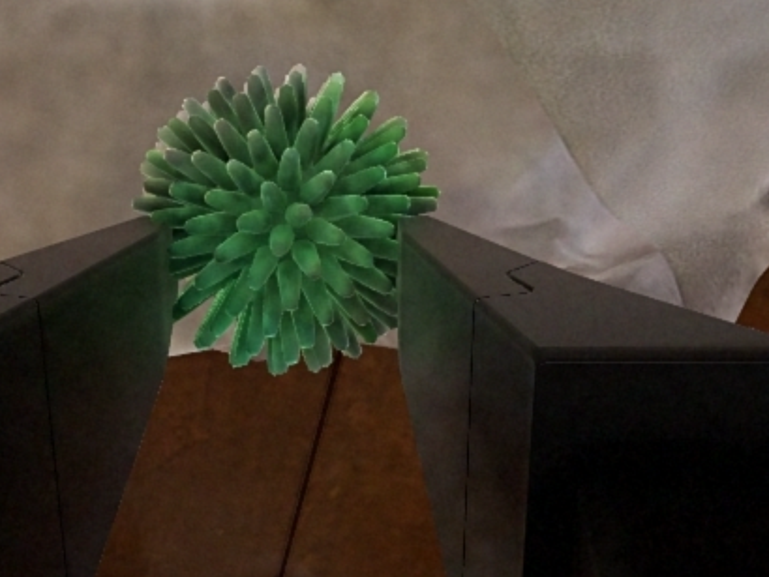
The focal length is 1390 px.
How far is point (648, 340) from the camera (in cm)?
10.1
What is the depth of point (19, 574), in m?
0.12
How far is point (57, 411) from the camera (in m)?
0.12
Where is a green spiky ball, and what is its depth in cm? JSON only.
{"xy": [308, 278], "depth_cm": 16.5}
